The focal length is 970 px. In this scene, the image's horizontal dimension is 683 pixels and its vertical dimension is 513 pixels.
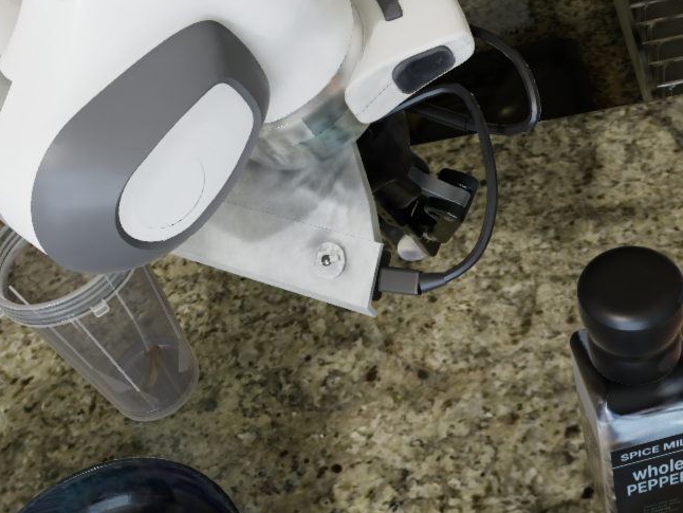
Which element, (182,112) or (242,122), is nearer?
(182,112)

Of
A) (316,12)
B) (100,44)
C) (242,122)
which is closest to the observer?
(100,44)

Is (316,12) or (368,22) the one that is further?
(368,22)

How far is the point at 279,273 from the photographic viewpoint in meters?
0.475

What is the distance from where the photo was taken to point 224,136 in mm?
383

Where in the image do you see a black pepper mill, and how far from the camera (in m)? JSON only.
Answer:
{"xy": [666, 478], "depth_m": 0.500}

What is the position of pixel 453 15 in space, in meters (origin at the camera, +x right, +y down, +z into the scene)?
(0.052, -0.113, 0.454)

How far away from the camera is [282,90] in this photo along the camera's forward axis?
0.424 meters

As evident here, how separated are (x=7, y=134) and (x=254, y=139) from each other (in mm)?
95

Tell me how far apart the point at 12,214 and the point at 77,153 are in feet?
0.143

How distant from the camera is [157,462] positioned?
589 mm

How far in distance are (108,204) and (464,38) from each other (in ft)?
0.626

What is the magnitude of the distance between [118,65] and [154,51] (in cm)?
1.4

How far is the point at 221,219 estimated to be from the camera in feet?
1.616

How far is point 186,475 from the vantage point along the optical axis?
0.586m

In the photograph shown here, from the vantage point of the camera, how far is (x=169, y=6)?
35.6 centimetres

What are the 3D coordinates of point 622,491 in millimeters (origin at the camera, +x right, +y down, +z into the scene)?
(145, 122, 503)

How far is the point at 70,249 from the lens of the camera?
370mm
